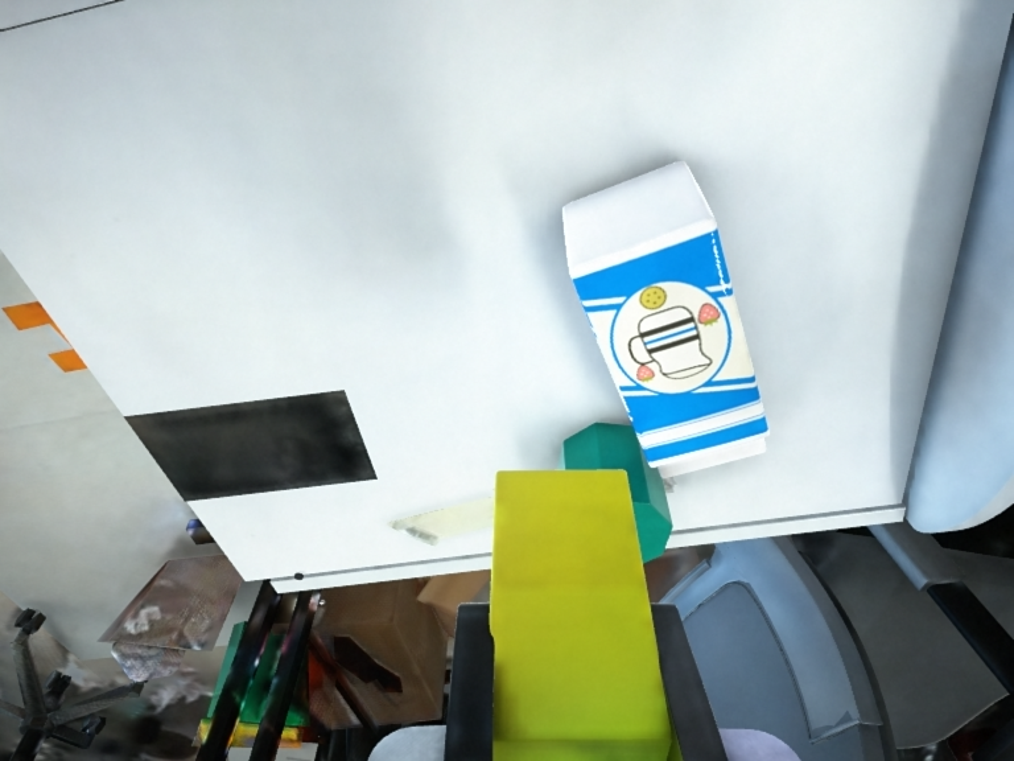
What's the grasp width for the blue white box at (614, 249)? approximately 38 mm
Please tell me the depth of the blue white box at (614, 249) as seen from the camera. approximately 172 mm
